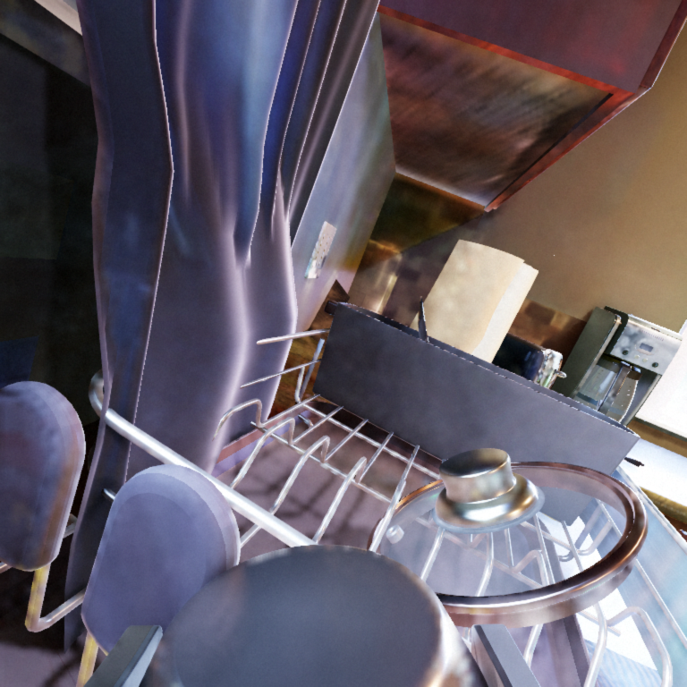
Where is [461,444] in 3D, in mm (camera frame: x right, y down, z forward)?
(119, 102, 403)

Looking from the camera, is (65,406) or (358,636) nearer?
(358,636)

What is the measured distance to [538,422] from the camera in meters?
0.37

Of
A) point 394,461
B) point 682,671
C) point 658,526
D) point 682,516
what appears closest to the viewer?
point 682,671

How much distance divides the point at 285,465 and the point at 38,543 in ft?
0.84

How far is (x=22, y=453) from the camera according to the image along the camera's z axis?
11.6cm

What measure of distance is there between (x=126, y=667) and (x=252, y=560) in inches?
1.17

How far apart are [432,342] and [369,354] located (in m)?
0.08

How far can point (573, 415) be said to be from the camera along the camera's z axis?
361 millimetres

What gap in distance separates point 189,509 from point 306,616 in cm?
3.6

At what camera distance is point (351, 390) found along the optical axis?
0.44 m

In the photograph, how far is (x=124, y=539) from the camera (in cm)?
10.0

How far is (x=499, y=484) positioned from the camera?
0.22 m

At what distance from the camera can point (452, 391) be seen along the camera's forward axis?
15.59 inches

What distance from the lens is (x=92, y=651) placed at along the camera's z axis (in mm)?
116

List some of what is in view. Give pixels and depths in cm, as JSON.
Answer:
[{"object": "cutlery box", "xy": [436, 393], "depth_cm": 40.2}]

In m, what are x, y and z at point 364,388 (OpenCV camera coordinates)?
(0.023, 0.049, 0.430)

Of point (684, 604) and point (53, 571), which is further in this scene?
point (684, 604)
